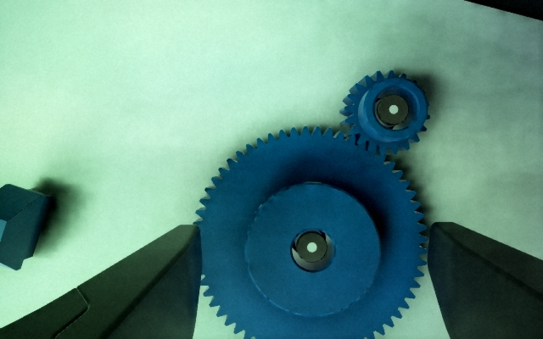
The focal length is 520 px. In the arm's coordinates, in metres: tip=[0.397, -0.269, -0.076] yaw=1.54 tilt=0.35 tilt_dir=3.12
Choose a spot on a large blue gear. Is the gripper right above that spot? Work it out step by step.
Large blue gear: pixel (350, 205)
Going straight down, the gripper lands at: (308, 235)
Offset right in the picture ≈ 0.011 m
Offset up in the picture ≈ 0.007 m
Picture right, in the arm's axes = (cos(yaw), sin(yaw)) = (cos(1.54), sin(1.54)) = (0.031, 1.000)
Picture up, in the arm's axes = (-sin(yaw), cos(yaw)) = (-1.000, 0.031)
Move = offset right × picture right + offset up × picture up = 0.011 × (0.031, 1.000) + 0.007 × (-1.000, 0.031) = (-0.007, 0.011) m
Goal = tip + move = (0.397, -0.269) + (-0.007, 0.011) = (0.390, -0.258) m
Distance to move = √((-0.007)² + 0.011²) = 0.013 m
Lined up (within 0.02 m)? 0.013 < 0.02, so yes
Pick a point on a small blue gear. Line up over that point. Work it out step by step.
Small blue gear: pixel (359, 119)
Going straight down, the gripper lands at: (308, 235)
Offset right in the picture ≈ 0.014 m
Offset up in the picture ≈ 0.029 m
Picture right, in the arm's axes = (cos(yaw), sin(yaw)) = (cos(1.54), sin(1.54)) = (0.031, 1.000)
Picture up, in the arm's axes = (-sin(yaw), cos(yaw)) = (-1.000, 0.031)
Move = offset right × picture right + offset up × picture up = 0.014 × (0.031, 1.000) + 0.029 × (-1.000, 0.031) = (-0.029, 0.015) m
Goal = tip + move = (0.397, -0.269) + (-0.029, 0.015) = (0.368, -0.254) m
Distance to move = √((-0.029)² + 0.015²) = 0.033 m
Lined up already (within 0.02 m)? 0.033 ≥ 0.02, so no
